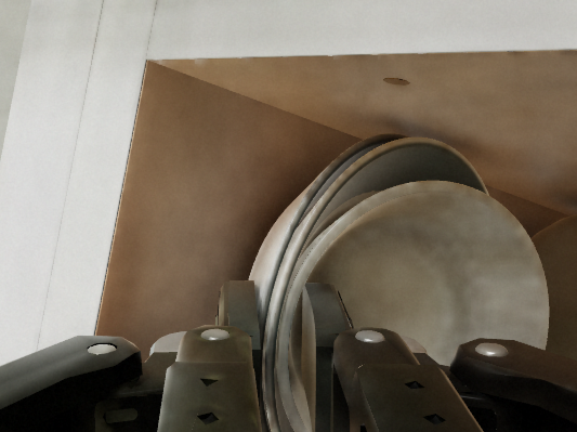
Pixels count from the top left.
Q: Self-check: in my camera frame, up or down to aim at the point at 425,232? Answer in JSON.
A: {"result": "up"}
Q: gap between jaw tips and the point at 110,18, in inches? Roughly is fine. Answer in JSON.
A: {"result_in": 3}
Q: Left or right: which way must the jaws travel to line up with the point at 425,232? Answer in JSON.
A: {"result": "right"}
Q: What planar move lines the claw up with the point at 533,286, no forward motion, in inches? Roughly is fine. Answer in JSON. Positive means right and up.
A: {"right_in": 2, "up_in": 0}
